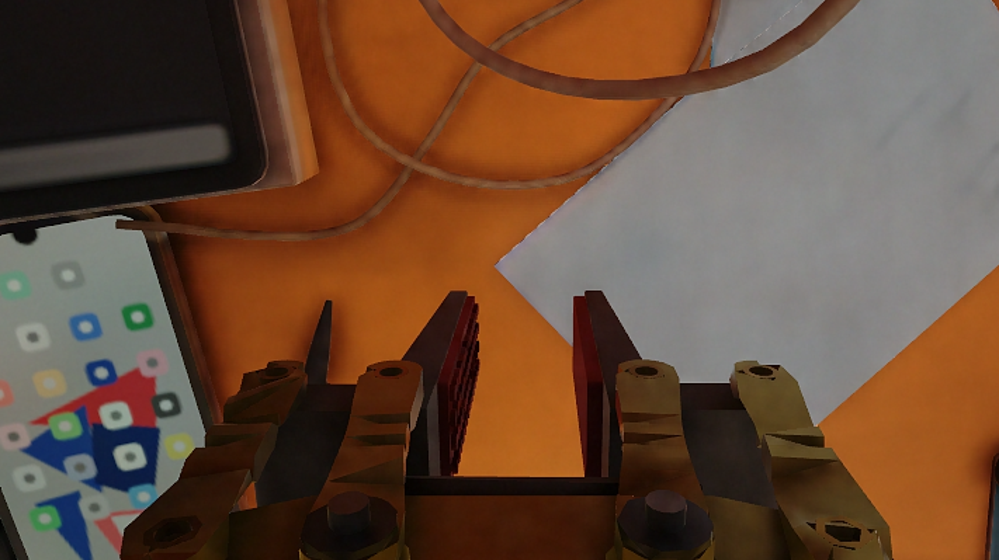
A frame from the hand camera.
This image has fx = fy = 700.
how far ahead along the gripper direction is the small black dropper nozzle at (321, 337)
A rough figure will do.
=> Approx. 3 inches
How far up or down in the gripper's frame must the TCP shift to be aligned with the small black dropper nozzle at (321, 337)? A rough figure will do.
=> 1 inch down
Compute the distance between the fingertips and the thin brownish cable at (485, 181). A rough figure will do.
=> Approx. 3 inches
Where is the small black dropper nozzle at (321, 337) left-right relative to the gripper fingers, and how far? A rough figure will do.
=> 3 inches to the left
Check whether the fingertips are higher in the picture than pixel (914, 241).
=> No
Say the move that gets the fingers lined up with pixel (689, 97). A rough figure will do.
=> 2 inches to the right; 2 inches up
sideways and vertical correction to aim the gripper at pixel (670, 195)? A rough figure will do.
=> 2 inches to the right; 1 inch up
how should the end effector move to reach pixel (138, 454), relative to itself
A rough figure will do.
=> 6 inches to the left; 3 inches down; 2 inches forward
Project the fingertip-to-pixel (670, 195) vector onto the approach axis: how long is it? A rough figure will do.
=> Approx. 4 inches
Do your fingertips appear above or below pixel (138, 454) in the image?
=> Above
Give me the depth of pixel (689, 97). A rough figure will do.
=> Approx. 10 inches
